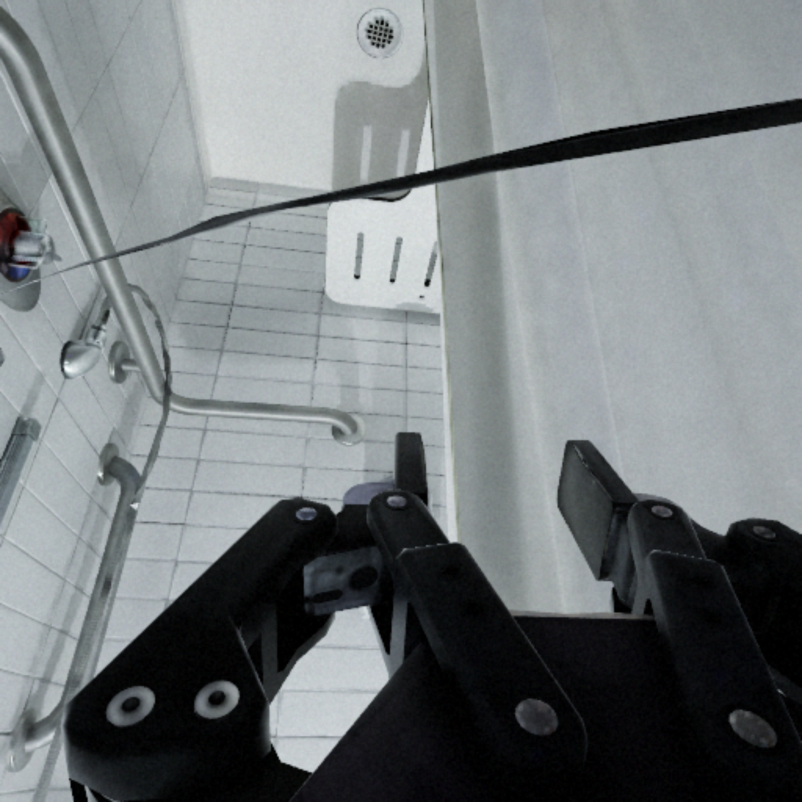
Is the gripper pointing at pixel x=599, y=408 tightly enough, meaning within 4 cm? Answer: No.
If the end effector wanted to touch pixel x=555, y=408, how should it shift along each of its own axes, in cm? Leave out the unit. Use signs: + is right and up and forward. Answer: 4.9, -2.0, 9.9
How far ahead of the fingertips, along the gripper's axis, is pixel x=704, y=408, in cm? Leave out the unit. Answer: 18.6
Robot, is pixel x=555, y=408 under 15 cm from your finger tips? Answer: Yes.
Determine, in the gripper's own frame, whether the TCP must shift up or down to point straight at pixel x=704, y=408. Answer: down
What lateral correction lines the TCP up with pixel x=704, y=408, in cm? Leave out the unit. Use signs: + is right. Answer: 17.2
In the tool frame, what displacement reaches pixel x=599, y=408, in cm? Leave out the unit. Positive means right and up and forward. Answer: 6.8, -1.8, 9.4
